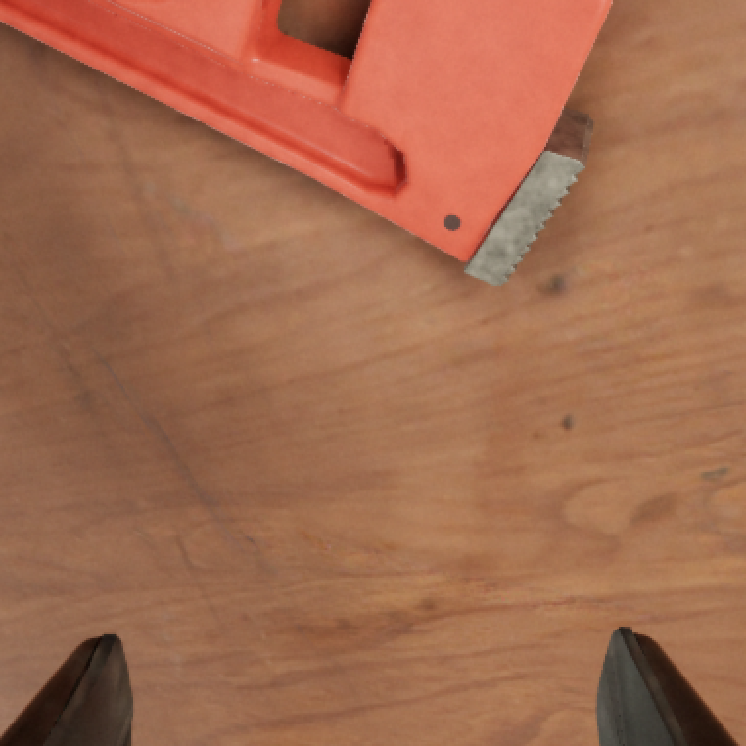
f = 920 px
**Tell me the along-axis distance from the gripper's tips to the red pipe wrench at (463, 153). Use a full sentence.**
The forward offset of the red pipe wrench from the gripper's fingertips along the gripper's pointing direction is 3.4 inches.

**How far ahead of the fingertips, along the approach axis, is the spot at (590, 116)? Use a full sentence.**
Along where the gripper points, the separation between its tips and the spot at (590, 116) is 4.0 inches.

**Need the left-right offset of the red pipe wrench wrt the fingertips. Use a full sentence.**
The left/right gap between the gripper fingers and the red pipe wrench measures 0.6 inches to the right.

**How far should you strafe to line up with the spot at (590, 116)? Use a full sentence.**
Relative to the jaws, the side-to-side position of the spot at (590, 116) is 1.5 inches to the right.

